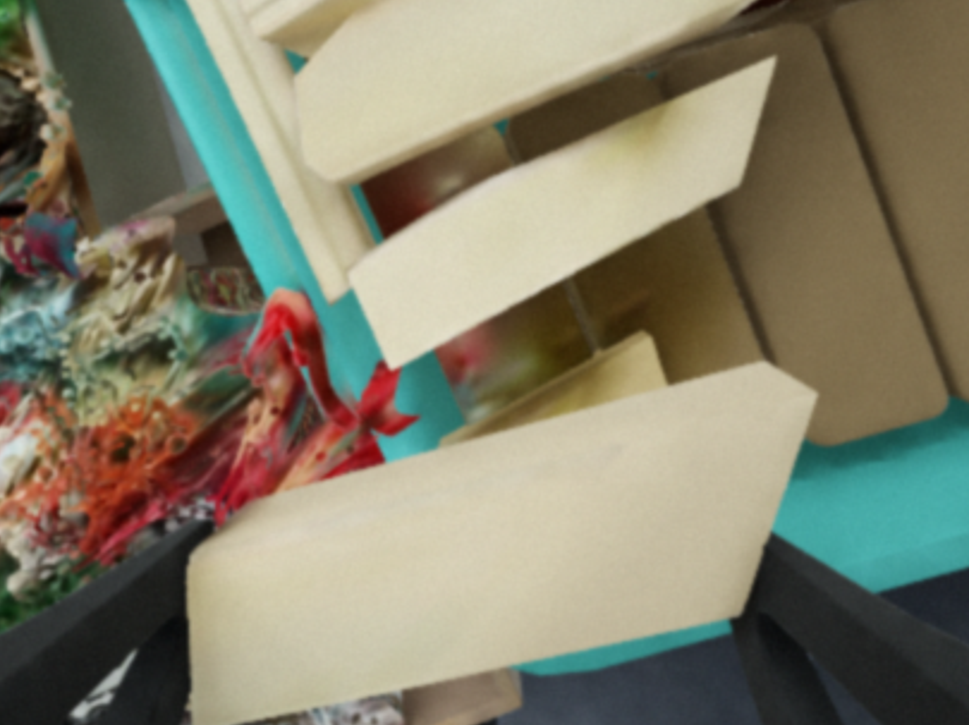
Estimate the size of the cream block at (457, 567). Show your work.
True span: about 9.5 cm
Endpoints: (189, 639), (789, 478)
Apparent span = sqrt((789 - 189)^2 + (639 - 478)^2) = 621 px
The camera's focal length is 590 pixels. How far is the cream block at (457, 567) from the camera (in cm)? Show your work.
Depth = focal length * true span / apparent span = 590 * 9.5 / 621 = 9.0 cm
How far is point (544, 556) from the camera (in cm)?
8.9
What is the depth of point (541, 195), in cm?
14.8
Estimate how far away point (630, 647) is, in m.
0.19
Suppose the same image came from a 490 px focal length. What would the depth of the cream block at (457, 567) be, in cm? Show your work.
Depth = focal length * true span / apparent span = 490 * 9.5 / 621 = 7.5 cm
